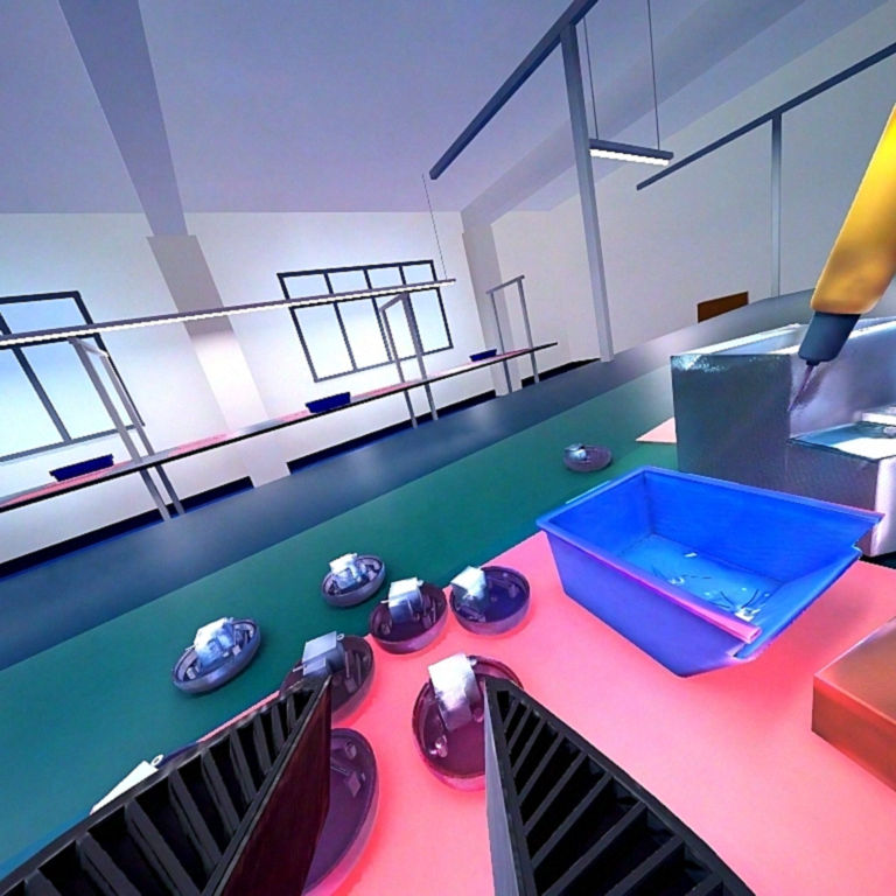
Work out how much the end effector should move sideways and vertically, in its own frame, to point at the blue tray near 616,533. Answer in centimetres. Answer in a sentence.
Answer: Shift 14.5 cm right and 1.7 cm down.
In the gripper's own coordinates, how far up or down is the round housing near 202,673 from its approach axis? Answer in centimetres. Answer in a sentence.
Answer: It's 12.9 cm down in the gripper's frame.
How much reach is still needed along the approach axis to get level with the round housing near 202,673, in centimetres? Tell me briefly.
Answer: Approx. 21.0 cm.
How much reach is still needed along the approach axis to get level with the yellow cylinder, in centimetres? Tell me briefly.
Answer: Approx. 12.2 cm.
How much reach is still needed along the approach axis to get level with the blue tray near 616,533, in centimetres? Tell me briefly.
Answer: Approx. 22.0 cm.
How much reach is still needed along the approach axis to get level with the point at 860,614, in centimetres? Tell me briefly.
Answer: Approx. 12.9 cm.
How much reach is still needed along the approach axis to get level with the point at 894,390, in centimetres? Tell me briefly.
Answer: Approx. 19.0 cm.
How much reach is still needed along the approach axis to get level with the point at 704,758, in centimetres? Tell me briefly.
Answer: Approx. 8.6 cm.
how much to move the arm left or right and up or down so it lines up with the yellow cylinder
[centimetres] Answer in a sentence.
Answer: Go 22.7 cm right and 15.9 cm up.
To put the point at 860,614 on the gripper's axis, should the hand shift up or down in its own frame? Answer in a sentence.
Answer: The gripper should go down.
